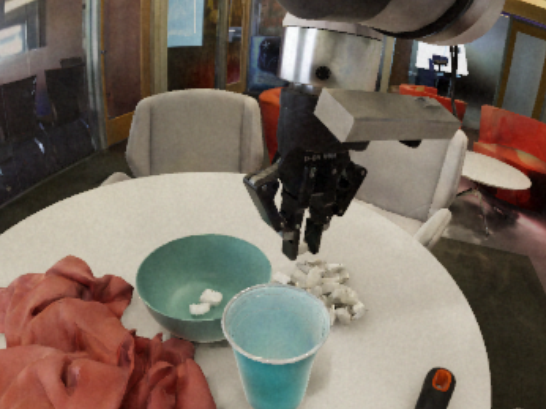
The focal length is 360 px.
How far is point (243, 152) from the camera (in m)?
1.387
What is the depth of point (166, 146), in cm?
134.5
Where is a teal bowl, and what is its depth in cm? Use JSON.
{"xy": [234, 264], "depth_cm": 49.8}
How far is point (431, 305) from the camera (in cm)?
50.6
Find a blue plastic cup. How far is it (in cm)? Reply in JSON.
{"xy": [276, 365], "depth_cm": 26.7}
